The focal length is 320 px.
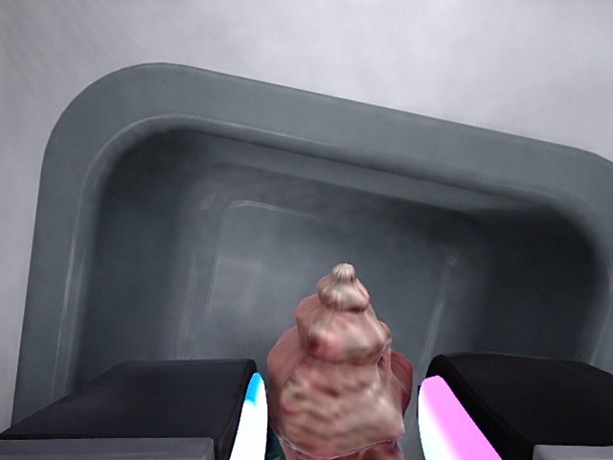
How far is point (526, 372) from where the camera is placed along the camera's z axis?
5.0cm

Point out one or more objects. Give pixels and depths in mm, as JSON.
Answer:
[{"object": "brown seashell", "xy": [352, 389], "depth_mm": 48}]

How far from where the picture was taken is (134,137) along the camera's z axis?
89 mm

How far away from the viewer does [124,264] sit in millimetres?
110

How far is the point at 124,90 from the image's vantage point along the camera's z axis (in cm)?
8.6

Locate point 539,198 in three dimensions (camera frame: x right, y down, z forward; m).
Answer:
(0.065, -0.009, 0.088)

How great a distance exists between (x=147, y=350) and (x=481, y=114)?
6.07 inches

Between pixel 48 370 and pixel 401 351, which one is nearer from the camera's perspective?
pixel 48 370

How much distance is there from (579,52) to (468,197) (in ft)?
0.15

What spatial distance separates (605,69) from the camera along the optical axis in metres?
0.09

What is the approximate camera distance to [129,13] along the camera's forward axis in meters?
0.09

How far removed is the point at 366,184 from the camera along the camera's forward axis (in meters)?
0.12

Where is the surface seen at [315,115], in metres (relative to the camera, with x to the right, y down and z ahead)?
(0.002, -0.031, 0.085)

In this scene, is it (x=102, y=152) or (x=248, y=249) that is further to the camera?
(x=248, y=249)

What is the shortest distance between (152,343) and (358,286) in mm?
126

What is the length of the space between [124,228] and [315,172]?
68mm

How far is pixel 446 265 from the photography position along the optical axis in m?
0.15

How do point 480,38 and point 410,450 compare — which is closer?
point 480,38
